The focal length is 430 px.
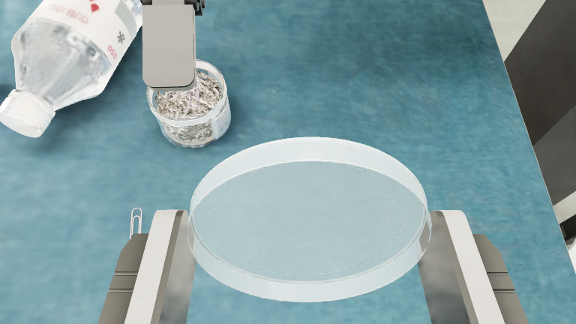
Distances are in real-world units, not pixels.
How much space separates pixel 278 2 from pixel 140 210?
0.776ft

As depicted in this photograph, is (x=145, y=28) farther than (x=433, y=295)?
Yes

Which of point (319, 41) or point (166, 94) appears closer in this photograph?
point (166, 94)

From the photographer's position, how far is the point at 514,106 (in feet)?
1.181

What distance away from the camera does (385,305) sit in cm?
28.3

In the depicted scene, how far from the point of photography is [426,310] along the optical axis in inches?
11.09

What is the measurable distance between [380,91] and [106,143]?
228 millimetres

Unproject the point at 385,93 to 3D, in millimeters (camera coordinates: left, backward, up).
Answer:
(-83, -365, 58)

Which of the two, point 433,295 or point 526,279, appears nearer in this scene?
point 433,295

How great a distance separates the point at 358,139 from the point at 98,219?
0.204 meters

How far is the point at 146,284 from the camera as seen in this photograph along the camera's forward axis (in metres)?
0.089

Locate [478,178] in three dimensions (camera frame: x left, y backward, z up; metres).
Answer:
(-0.145, -0.328, -0.012)

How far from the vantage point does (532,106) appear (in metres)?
0.538

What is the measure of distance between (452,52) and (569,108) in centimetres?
18.4

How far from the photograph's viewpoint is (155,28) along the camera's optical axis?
18.8 cm

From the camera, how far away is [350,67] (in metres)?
0.377

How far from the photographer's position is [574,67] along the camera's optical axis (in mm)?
461
